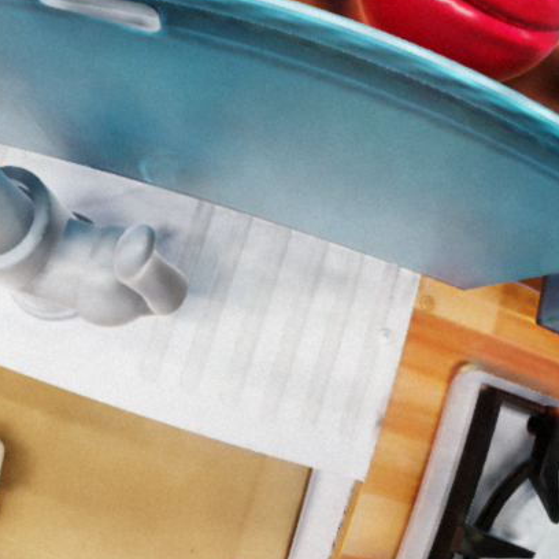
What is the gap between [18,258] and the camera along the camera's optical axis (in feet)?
0.473

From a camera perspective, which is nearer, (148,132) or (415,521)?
(148,132)

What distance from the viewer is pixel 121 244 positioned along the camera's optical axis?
4.76 inches

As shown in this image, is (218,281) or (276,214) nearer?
(276,214)

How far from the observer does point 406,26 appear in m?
0.102

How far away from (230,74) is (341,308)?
0.154 metres

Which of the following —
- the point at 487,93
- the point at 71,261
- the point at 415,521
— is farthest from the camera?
the point at 415,521

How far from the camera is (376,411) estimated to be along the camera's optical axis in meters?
0.224

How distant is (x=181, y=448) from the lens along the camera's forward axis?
0.296 meters

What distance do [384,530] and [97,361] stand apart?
0.494ft

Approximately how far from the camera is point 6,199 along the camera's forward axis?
12.8cm

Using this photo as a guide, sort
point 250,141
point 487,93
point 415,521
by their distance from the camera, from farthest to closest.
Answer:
point 415,521, point 250,141, point 487,93

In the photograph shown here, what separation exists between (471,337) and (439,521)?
89 millimetres

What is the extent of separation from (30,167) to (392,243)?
173mm

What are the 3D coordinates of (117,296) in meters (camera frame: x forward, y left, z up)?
(0.161, 0.052, -0.005)

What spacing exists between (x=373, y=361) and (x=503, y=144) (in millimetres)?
157

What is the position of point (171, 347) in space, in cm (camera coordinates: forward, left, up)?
(21.8, 4.7, -2.9)

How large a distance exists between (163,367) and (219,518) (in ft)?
0.419

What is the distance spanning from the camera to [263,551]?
0.926ft

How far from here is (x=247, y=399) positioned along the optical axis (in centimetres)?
21.8

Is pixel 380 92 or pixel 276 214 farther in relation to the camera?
pixel 276 214

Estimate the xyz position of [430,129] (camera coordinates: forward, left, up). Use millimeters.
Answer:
(91, -28, 28)

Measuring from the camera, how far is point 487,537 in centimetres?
18.3
